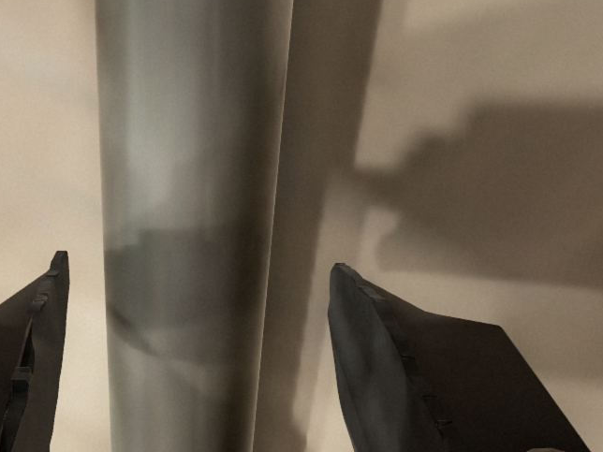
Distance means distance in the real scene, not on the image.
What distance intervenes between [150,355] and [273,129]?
0.115ft

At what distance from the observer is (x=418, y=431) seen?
0.09 metres

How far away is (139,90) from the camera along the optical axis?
0.10 meters

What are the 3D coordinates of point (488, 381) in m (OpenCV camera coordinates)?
(0.017, 0.014, 0.090)

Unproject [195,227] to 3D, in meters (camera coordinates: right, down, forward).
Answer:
(-0.012, 0.000, 0.115)

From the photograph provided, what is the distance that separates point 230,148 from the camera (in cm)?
11.0

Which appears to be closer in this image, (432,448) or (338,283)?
(432,448)

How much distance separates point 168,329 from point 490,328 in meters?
0.04

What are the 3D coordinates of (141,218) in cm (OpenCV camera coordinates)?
(-1.9, -0.1, 11.5)

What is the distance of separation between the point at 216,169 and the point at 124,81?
1.4 centimetres

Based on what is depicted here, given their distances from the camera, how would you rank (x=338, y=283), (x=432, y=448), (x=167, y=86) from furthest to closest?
1. (x=338, y=283)
2. (x=167, y=86)
3. (x=432, y=448)

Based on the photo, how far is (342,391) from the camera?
4.68 inches

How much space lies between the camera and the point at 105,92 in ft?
0.36

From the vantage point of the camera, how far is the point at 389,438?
0.10 metres

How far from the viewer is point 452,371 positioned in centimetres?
9.1

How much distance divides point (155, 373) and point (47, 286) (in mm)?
22

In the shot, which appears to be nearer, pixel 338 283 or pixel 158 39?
pixel 158 39

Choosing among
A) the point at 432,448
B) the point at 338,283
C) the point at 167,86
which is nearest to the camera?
the point at 432,448

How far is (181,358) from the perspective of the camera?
127 millimetres

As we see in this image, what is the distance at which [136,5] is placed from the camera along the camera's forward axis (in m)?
0.10

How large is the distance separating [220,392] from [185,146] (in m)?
0.04

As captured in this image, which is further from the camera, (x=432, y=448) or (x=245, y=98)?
(x=245, y=98)

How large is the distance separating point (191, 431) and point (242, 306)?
22 mm
